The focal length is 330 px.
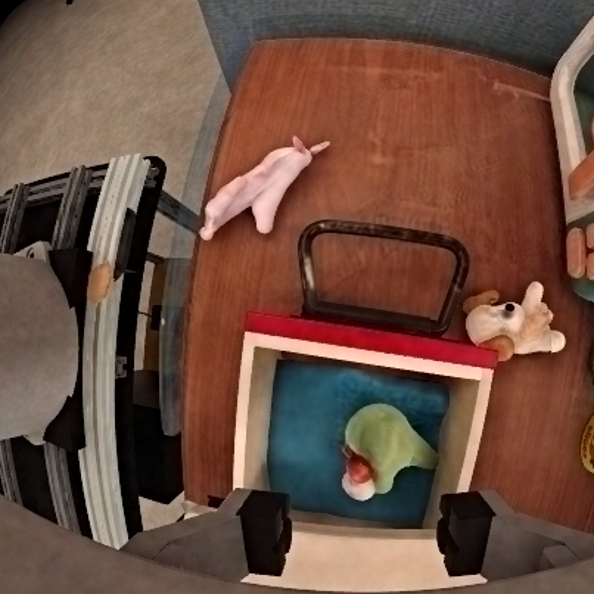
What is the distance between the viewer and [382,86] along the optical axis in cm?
23.8

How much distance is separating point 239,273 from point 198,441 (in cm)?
13.0

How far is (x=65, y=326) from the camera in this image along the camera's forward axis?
227mm

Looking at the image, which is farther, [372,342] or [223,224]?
[223,224]

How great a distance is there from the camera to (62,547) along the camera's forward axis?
3.1 cm

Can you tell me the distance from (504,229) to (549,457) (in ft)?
0.59

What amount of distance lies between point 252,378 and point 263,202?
5.00 inches

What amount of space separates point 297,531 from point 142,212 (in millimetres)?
302

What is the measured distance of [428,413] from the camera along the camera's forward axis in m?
0.17

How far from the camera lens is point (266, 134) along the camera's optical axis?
250mm

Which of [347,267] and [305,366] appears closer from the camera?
[305,366]

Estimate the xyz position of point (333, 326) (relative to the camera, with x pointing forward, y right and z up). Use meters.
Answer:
(0.139, 0.015, -0.012)

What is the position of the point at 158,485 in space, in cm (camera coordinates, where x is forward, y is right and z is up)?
(43.5, -23.1, -28.0)

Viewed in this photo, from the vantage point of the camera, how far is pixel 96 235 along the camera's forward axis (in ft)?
0.88

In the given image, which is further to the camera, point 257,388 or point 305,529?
point 257,388

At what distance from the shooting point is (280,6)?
0.25 meters

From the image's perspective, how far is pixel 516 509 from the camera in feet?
0.59

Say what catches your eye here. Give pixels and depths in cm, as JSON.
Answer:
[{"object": "green plush toy", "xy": [375, 466], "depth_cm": 12.3}, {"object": "open drawer", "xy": [317, 338], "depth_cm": 14.0}, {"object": "pink plush toy", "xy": [245, 189], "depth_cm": 22.6}]
